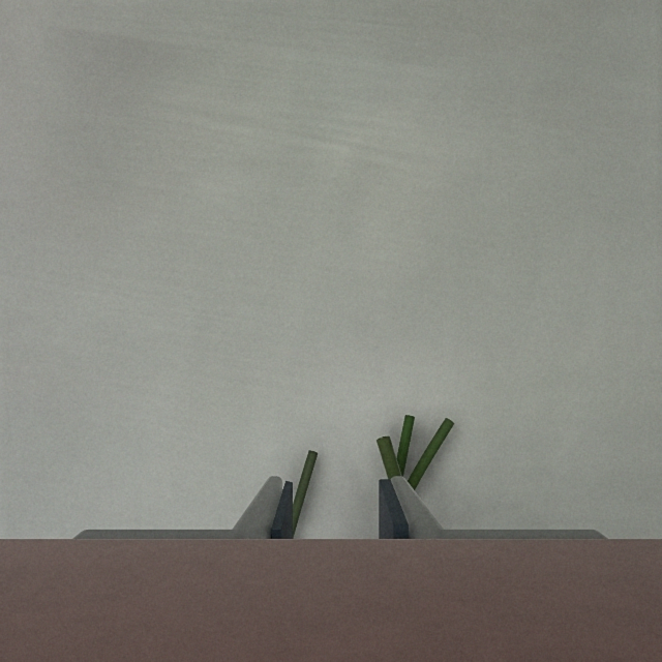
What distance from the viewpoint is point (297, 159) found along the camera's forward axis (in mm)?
319

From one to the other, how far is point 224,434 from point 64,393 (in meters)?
0.078

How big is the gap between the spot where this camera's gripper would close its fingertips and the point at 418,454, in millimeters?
103

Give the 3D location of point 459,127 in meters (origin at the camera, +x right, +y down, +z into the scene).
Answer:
(0.059, -0.093, 0.311)

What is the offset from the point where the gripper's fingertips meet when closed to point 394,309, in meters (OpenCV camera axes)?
(0.026, -0.059, 0.115)

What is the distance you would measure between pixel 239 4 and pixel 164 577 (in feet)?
1.099

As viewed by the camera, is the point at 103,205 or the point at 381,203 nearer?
the point at 381,203

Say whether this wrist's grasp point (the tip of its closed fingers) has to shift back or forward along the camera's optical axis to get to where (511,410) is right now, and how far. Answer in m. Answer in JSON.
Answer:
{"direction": "forward", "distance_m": 0.097}

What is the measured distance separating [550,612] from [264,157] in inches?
11.19

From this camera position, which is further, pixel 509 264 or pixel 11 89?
pixel 11 89

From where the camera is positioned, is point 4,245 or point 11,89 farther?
point 11,89

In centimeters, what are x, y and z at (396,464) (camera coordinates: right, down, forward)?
(2.3, 4.8, 24.2)

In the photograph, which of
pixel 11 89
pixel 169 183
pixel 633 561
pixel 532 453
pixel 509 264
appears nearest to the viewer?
pixel 633 561

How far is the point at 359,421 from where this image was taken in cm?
28.3

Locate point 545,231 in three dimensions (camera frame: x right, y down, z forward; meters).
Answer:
(0.092, -0.043, 0.293)

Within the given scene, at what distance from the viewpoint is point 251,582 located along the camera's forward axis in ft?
0.239

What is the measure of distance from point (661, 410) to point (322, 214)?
0.163 m

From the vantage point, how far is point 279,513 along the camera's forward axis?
148 millimetres

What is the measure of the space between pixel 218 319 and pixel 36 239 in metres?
0.102

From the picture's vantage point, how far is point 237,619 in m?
0.063

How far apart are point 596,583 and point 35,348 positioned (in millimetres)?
292

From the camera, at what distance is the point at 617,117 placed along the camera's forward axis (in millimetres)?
302

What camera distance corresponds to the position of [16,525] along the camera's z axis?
0.961ft

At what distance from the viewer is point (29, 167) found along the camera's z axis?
340 millimetres

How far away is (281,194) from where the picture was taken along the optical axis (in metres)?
0.316

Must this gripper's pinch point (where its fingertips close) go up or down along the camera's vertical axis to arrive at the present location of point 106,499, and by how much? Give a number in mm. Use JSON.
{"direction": "down", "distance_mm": 22}

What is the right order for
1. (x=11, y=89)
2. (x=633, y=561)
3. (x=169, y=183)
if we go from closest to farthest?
1. (x=633, y=561)
2. (x=169, y=183)
3. (x=11, y=89)
